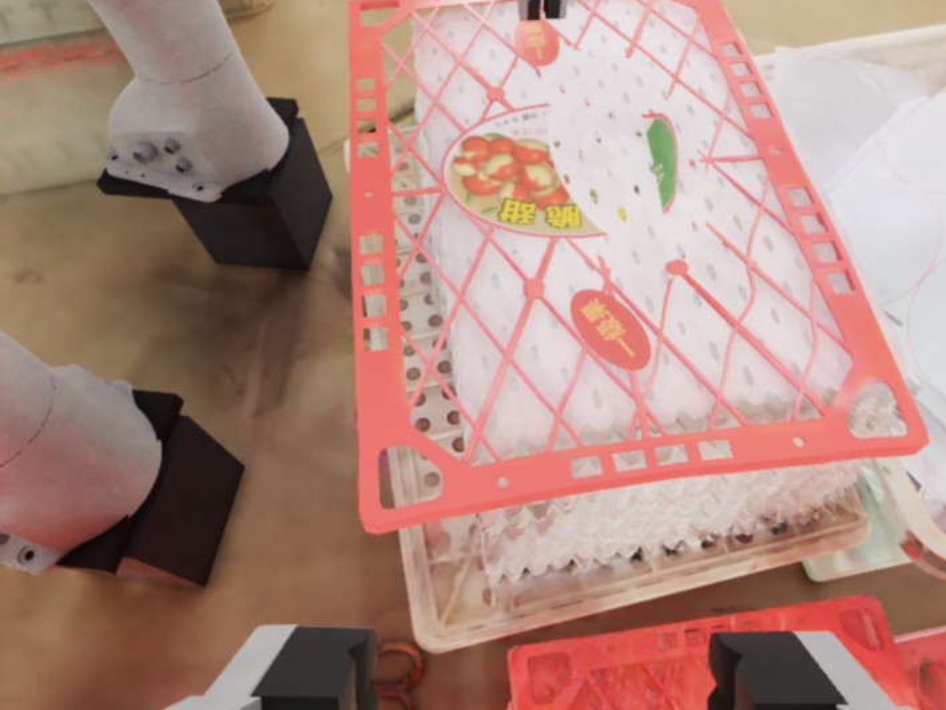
### Lining up with the spot at pixel [492, 356] — what's the left/right and up/down move for the gripper? Roughly is fine.
2 cm to the left, then 1 cm up

### Lining up with the white perforated sheet seen at [692, 125] — what's the left/right and up/down move for the gripper? Roughly is fine.
11 cm to the right, then 16 cm up

### Lining up with the spot at pixel [611, 161] — what's the left/right and up/down move for the gripper? Roughly is fine.
5 cm to the right, then 13 cm up

### Lining up with the spot at pixel [659, 262] — what's the left/right and up/down move for the gripper? Roughly is fine.
8 cm to the right, then 6 cm up

### Which way should I jog the tool to line it up with the red plastic lattice crate lid seen at [393, 428], left or right?
left

### How far forward must the end effector still travel before its fingertips draw even with the spot at pixel [659, 262]? Roughly is fine.
about 31 cm

### how far away is the white perforated sheet seen at [692, 125] from the camera in this shot
Roughly is fine.
about 45 cm

